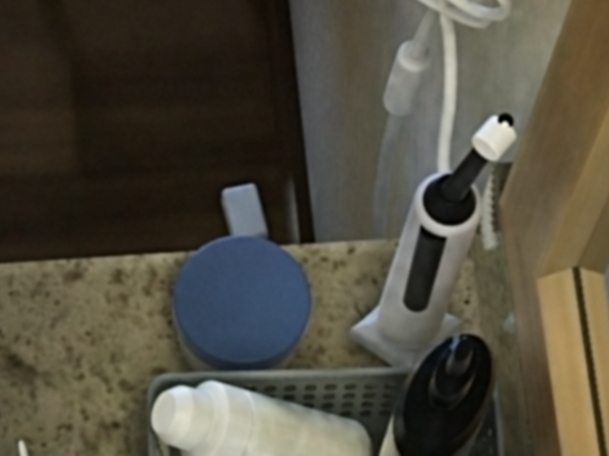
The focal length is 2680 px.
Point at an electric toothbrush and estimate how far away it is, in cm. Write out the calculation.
Position in the image: (426, 253)
Opposite edges: (397, 249), (460, 271)
Span in the image = √((460 - 397)² + (271 - 249)²) = 67 px
True span ≈ 2.7 cm
Depth = focal length · true span / span in the image = 2680 · 2.7 / 67 = 108.0 cm
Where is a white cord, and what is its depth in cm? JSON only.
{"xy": [407, 97], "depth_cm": 131.2}
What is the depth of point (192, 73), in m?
2.19
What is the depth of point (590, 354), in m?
1.04
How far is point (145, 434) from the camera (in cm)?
117.4
